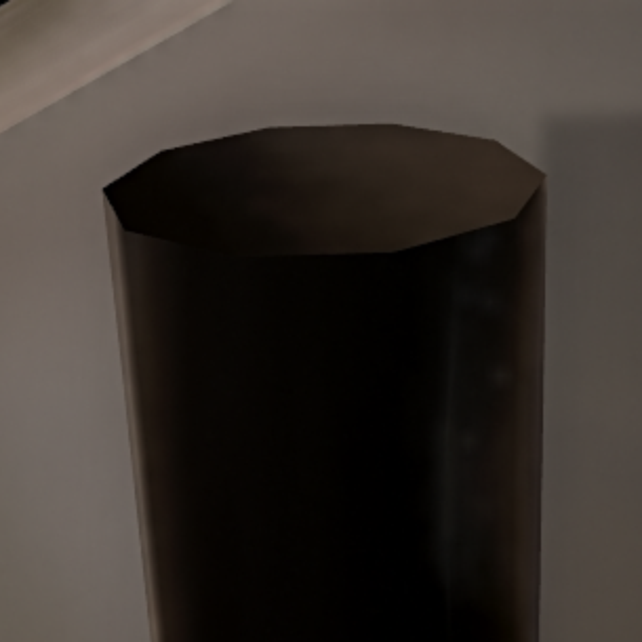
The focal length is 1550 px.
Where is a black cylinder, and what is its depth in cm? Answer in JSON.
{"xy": [342, 493], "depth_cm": 9.8}
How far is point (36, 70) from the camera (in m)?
0.172
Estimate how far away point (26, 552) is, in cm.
14.9
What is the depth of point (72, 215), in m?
0.135
